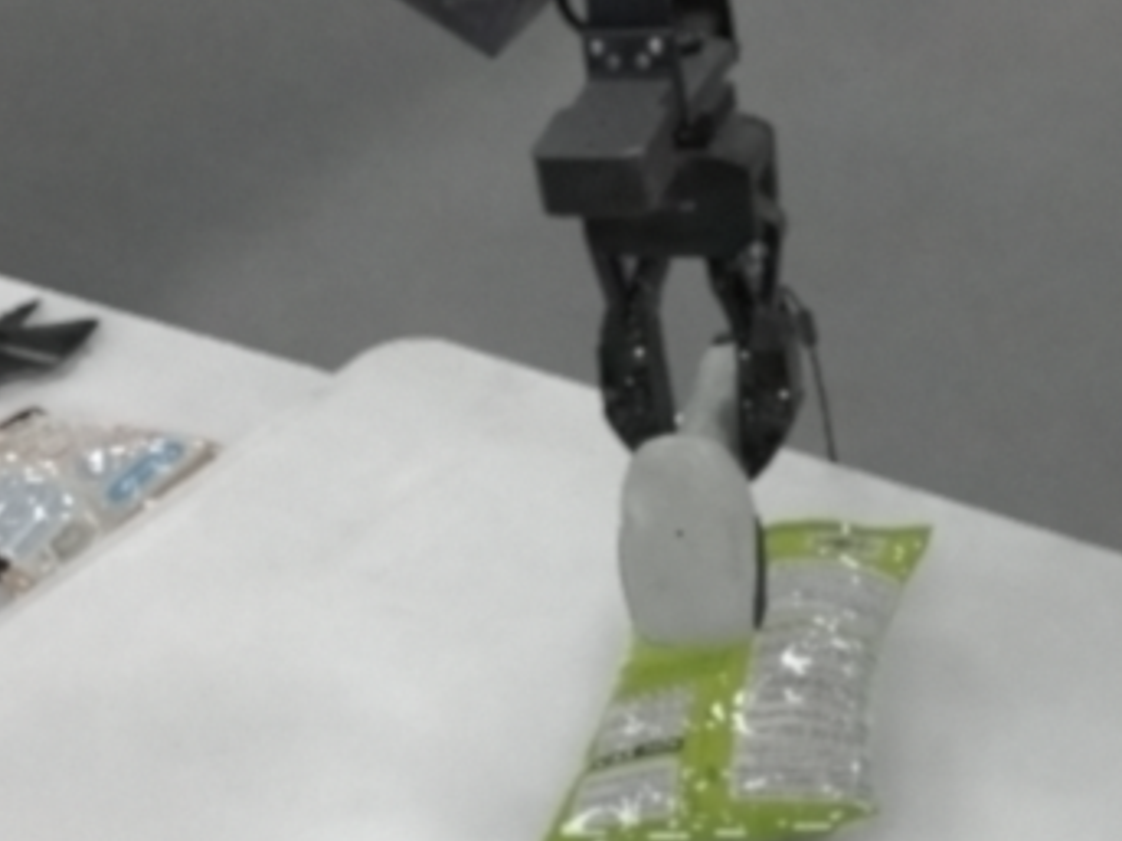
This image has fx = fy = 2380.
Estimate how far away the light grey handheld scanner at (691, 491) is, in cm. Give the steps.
True size: about 6.1 cm
Edges: (618, 501), (748, 485)
Apparent size = sqrt((748 - 618)^2 + (501 - 485)^2) = 131 px
Distance = focal length * true size / apparent size = 2380 * 6.1 / 131 = 110.8 cm
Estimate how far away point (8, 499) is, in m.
1.52
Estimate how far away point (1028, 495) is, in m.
2.68
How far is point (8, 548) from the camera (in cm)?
149.5
